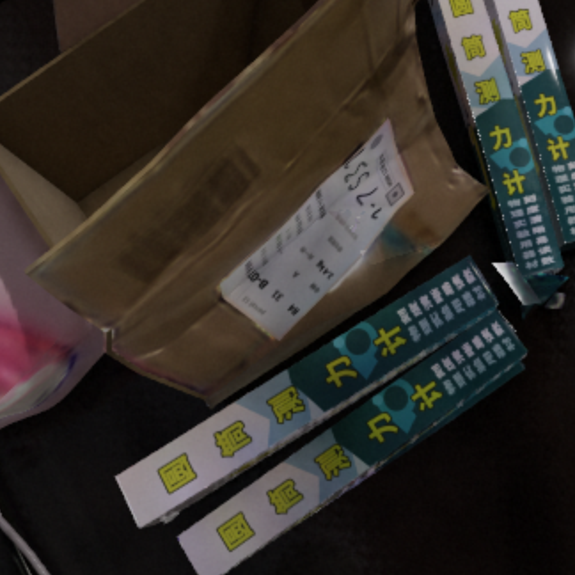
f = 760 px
Tip to tip, the packed box at <247, 529> measures about 221 mm.
The estimated width of the packed box at <247, 529> is 35 mm.
The white cord at <6, 529> has a depth from the camera of 477 mm.
